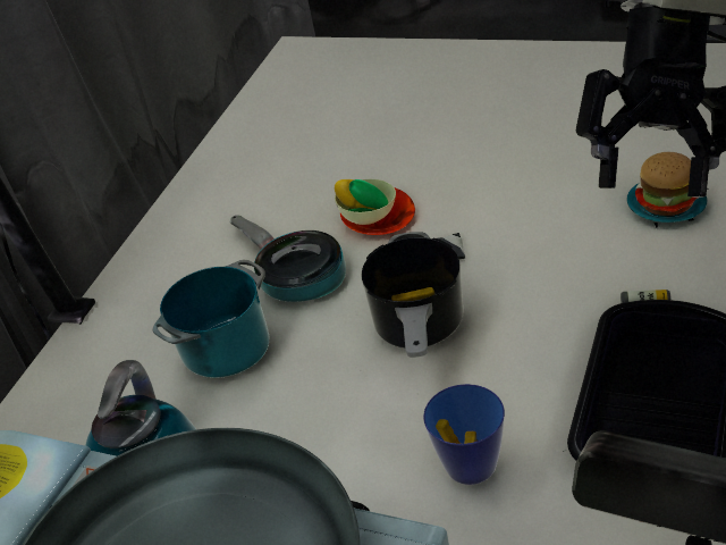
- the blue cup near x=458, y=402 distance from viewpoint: 100 cm
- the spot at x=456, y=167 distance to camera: 142 cm
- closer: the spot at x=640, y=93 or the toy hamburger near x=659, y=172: the spot at x=640, y=93
